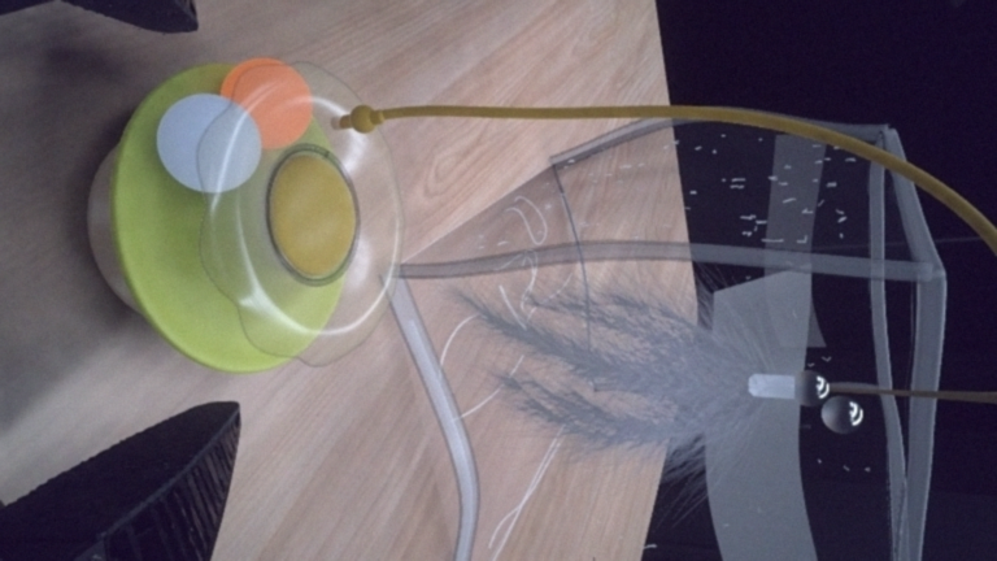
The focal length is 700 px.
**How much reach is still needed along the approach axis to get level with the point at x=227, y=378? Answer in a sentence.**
Projected onto the approach axis, the distance from the fingertips to the point at x=227, y=378 comes to 0.029 meters.

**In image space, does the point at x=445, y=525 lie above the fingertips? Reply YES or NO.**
NO.

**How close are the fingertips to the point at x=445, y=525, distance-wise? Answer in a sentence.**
Measured from the fingertips, the point at x=445, y=525 is 0.220 meters away.

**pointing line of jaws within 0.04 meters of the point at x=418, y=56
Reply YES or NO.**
NO.

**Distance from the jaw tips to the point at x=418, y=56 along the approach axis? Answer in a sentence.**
The gripper's remaining advance to be level with the point at x=418, y=56 is 0.160 meters.

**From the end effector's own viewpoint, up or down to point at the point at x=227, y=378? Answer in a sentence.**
To be aimed dead at the point at x=227, y=378, I should move in my camera view down.

